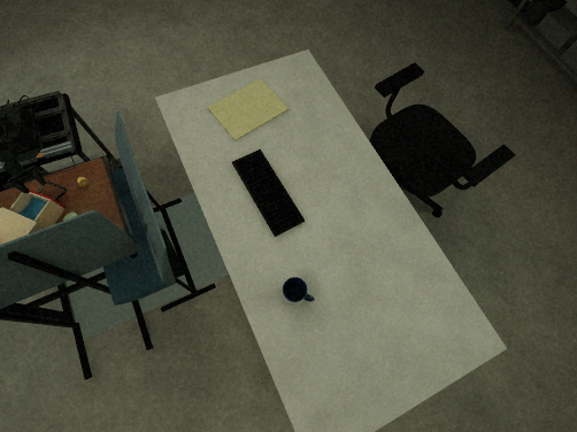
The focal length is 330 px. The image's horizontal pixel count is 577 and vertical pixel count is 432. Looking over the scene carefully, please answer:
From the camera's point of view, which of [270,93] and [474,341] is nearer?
[474,341]

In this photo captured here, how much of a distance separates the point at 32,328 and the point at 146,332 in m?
0.591

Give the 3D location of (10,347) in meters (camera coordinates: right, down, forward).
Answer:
(-1.410, 0.670, 1.702)

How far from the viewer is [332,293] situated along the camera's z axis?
44.84 inches

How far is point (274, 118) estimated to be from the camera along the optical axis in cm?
141.7

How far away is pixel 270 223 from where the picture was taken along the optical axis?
1213mm

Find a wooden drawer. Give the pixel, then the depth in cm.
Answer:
[54,205], 123.5 cm

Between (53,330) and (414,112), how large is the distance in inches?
88.01

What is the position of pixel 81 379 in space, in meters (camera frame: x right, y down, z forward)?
(-1.031, 0.816, 1.654)

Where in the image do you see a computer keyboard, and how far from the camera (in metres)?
[262, 183], 1.273 metres

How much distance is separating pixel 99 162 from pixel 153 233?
0.443 metres

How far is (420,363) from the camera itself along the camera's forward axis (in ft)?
3.477

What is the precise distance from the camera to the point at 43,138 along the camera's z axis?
55.37 inches

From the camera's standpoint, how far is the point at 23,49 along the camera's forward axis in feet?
8.084

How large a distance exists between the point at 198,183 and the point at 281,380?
77.1cm

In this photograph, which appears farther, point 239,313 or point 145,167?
point 145,167

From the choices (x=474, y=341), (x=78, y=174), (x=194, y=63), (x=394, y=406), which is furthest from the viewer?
(x=194, y=63)

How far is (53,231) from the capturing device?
3.230ft

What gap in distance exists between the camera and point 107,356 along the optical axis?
169.7cm

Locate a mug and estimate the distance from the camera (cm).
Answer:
[292, 288], 113.4 cm
